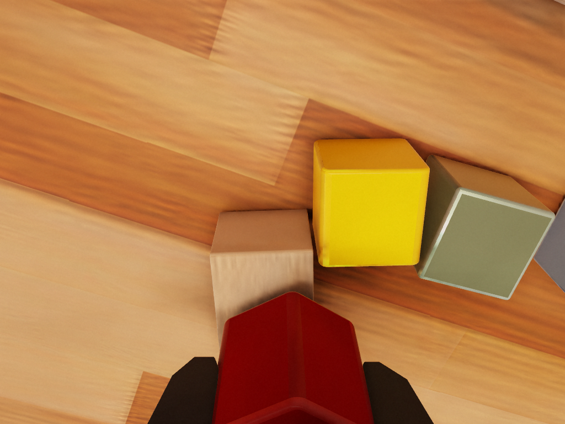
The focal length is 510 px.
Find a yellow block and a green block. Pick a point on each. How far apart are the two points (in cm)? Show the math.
Yellow block: at (371, 183), depth ≈ 13.4 cm
Green block: at (496, 221), depth ≈ 13.9 cm
Offset in the image plane ≈ 3.6 cm
Depth offset = 13.9 − 13.4 = 0.5 cm
Total distance = √(offset in the image plane² + depth offset²) = √(3.6² + 0.5²) = 3.6 cm
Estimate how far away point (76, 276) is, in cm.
17.9
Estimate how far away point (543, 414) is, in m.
0.210
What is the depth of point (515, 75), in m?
0.152
